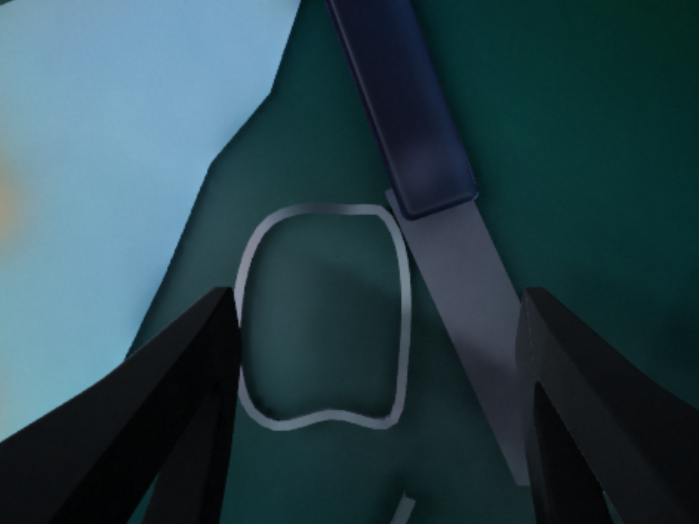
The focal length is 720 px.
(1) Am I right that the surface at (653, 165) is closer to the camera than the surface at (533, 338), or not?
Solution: No
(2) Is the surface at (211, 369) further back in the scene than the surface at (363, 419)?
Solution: No
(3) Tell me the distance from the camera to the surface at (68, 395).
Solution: About 147 mm
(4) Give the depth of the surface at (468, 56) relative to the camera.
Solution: About 139 mm
